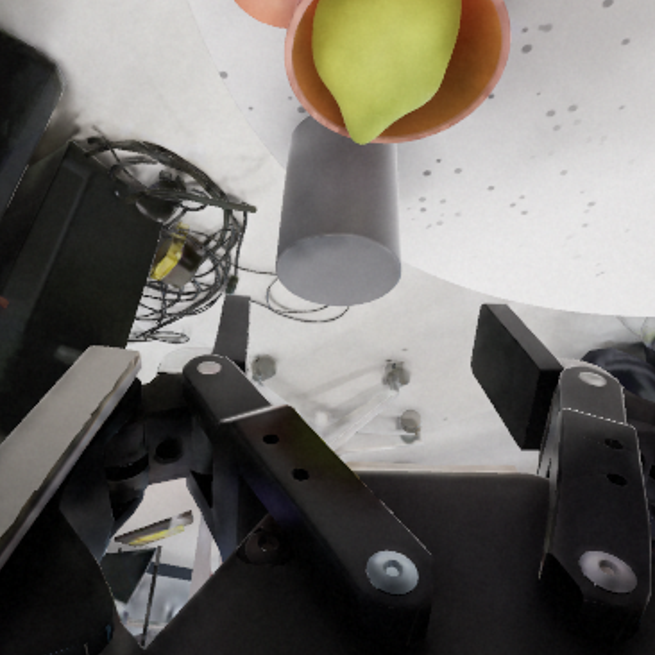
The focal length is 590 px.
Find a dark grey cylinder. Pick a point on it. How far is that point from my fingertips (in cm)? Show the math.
Where the fingertips would meet: at (362, 317), depth ≈ 16.9 cm
Dark grey cylinder: at (331, 253), depth ≈ 19.2 cm
Ahead = object depth - fingertip depth = 19.2 - 16.9 = 2.3 cm
Right of the fingertips ≈ -0.7 cm
Down from the fingertips ≈ -1.9 cm
Distance = √(ahead² + right² + down²) = √(2.3² + (-0.7)² + (-1.9)²) = 3.1 cm
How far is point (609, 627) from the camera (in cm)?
6.6
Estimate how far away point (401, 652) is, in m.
0.07
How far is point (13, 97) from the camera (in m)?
0.80
